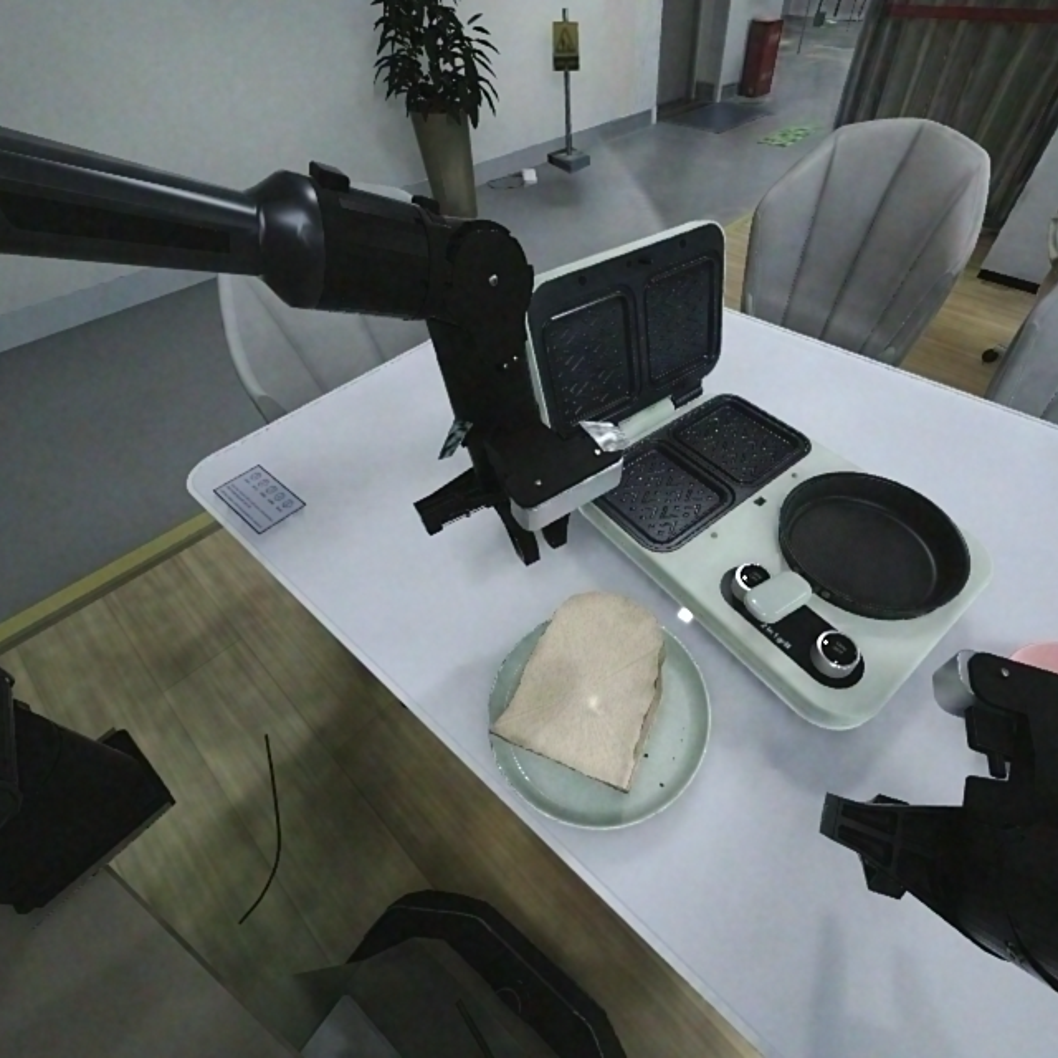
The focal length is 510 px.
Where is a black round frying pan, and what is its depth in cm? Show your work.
Pixel: (862, 531)
Endpoints: (782, 547), (966, 543)
Size in the image = √((966 - 782)² + (547 - 543)²) = 184 px
Actual size ≈ 16.6 cm
Distance from the camera = focal length × actual size / size in the image = 510 × 16.6 / 184 = 46.0 cm
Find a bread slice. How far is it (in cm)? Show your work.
Pixel: (566, 711)
Endpoints: (557, 761), (627, 597)
Size in the image = √((627 - 557)² + (761 - 597)²) = 178 px
Actual size ≈ 13.6 cm
Distance from the camera = focal length × actual size / size in the image = 510 × 13.6 / 178 = 39.0 cm
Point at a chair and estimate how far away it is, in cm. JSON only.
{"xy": [835, 275], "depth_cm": 125.8}
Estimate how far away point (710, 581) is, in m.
0.456
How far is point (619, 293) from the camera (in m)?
0.486
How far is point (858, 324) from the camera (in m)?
1.247
